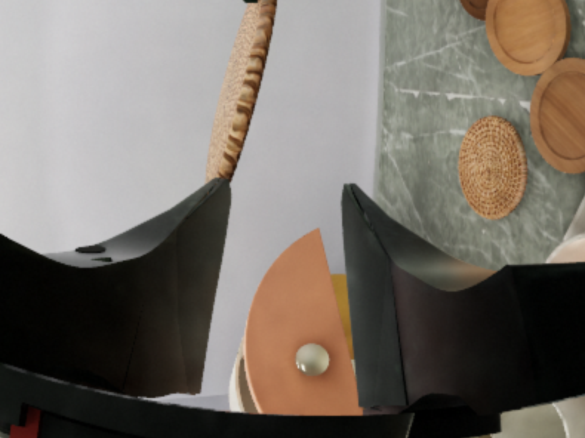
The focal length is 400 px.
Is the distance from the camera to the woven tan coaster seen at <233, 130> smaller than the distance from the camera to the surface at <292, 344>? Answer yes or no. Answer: Yes.
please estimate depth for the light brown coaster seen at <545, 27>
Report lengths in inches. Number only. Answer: 10.0
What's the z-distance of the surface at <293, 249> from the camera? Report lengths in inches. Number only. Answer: 13.0
